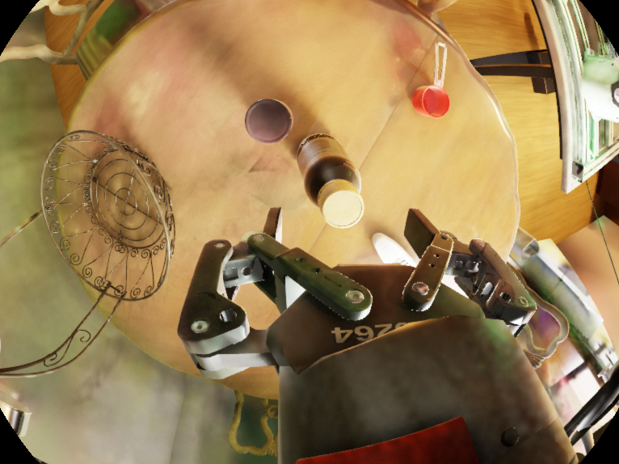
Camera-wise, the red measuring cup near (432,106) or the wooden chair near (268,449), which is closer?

the red measuring cup

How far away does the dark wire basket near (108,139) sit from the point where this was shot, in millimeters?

221 millimeters, roughly.

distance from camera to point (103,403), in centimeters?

Maybe 74.2 centimeters.

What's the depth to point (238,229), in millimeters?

Roughly 422 millimeters from the viewpoint.

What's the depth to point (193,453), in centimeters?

Estimated at 98.4 centimeters.

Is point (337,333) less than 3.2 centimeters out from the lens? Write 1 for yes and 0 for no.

0

